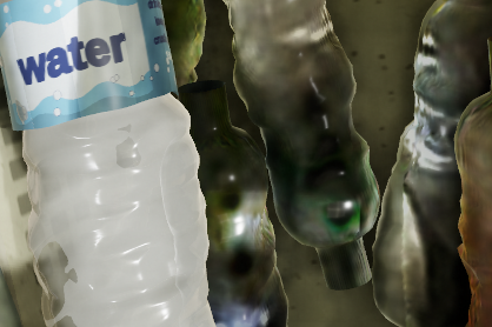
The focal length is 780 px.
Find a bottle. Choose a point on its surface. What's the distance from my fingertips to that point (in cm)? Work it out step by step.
Where the fingertips would meet: at (270, 104), depth: about 13.7 cm
Bottle: at (314, 141), depth: about 42.3 cm
Ahead = object depth - fingertip depth = 42.3 - 13.7 = 28.6 cm
Right of the fingertips: about 5.9 cm
Down from the fingertips: about 1.6 cm
Distance = sqrt(ahead^2 + right^2 + down^2) = sqrt(28.6^2 + 5.9^2 + 1.6^2) = 29.2 cm
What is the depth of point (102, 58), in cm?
35.9
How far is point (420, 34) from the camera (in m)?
0.425
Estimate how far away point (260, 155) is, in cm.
43.5
